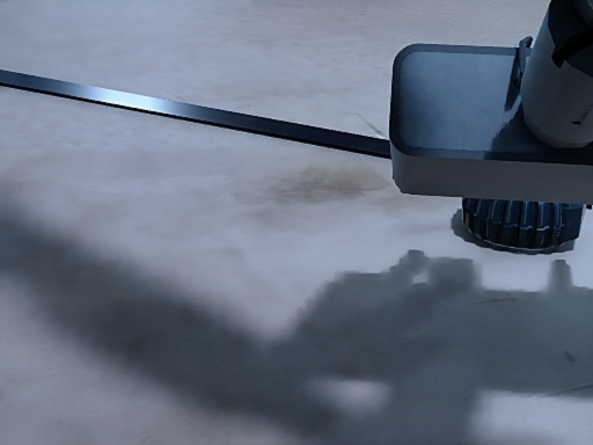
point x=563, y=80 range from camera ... 36.0 cm.
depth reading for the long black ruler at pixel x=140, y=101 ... 86.4 cm.
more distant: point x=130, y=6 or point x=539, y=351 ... Point x=130, y=6.
